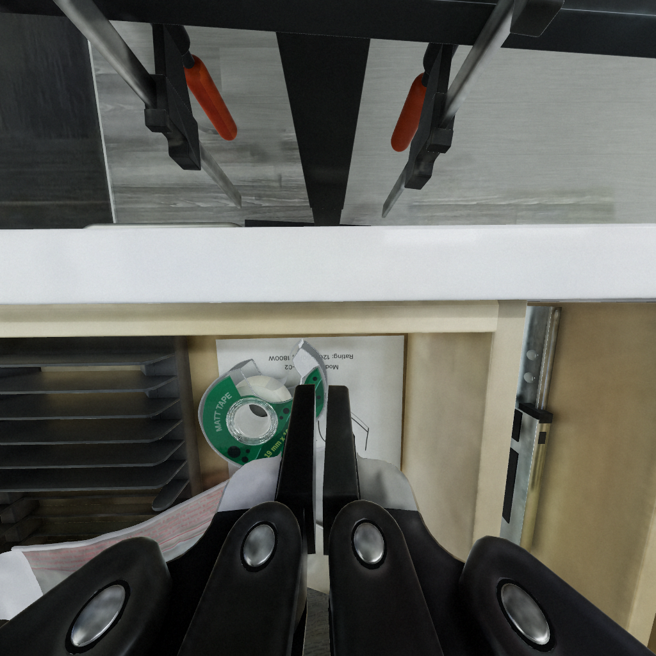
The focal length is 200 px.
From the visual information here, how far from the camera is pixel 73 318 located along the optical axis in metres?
0.074

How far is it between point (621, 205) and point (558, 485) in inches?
54.61

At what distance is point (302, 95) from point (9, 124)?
138.7cm

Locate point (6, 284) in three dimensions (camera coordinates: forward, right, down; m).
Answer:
(0.053, -0.083, -0.011)

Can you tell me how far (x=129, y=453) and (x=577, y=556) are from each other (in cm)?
28.1

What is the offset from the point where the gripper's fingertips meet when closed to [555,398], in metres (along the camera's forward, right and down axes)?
(0.047, 0.142, 0.014)

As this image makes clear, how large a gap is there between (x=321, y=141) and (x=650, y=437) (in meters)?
0.396

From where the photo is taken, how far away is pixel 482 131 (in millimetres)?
778

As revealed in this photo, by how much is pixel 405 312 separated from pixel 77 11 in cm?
20.7

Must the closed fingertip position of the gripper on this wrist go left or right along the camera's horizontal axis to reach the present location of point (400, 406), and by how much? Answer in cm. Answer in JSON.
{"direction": "right", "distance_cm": 6.1}

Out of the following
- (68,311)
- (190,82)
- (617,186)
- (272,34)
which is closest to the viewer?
(68,311)

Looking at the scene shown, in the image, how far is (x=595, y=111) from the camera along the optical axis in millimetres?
772

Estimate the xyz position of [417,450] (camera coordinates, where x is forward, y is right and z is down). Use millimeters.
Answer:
(143, 63, 86)

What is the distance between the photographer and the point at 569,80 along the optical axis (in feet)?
2.486

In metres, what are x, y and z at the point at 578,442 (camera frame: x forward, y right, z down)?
(0.113, 0.140, 0.064)

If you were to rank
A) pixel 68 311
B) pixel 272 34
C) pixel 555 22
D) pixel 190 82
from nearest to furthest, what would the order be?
1. pixel 68 311
2. pixel 555 22
3. pixel 190 82
4. pixel 272 34

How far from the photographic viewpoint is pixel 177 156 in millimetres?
166

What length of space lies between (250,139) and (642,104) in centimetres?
149.8

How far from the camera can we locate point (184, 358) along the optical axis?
0.501ft

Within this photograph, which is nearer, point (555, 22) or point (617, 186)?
point (555, 22)

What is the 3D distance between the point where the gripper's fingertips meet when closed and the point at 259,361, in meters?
0.095

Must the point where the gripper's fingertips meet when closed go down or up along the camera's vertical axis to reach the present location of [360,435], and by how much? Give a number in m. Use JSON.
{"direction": "down", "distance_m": 0.060}

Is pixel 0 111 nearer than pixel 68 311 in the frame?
No

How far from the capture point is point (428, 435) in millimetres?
126

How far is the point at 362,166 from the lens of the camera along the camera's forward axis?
2.596 feet

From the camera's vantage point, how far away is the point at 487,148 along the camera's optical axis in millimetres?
786

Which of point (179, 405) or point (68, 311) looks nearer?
point (68, 311)
